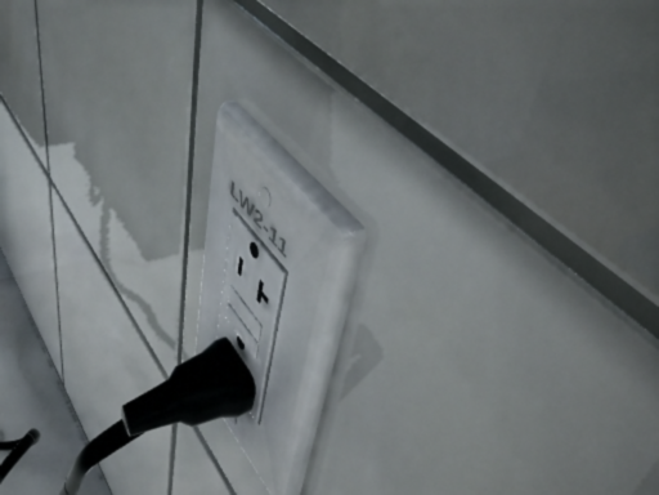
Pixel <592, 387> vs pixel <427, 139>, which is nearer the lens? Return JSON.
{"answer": "pixel <592, 387>"}
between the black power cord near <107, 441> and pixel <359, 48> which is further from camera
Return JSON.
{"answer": "black power cord near <107, 441>"}
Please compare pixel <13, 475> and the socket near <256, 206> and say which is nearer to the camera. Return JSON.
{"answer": "socket near <256, 206>"}
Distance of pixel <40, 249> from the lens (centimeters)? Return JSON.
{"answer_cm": 54.0}
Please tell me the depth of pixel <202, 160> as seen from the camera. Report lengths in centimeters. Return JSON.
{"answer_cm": 25.5}
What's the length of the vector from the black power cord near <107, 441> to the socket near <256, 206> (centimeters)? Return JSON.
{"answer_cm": 9.3}
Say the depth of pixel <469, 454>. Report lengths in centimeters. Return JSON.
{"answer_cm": 16.5}
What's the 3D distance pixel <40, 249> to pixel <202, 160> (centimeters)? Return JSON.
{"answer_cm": 33.6}
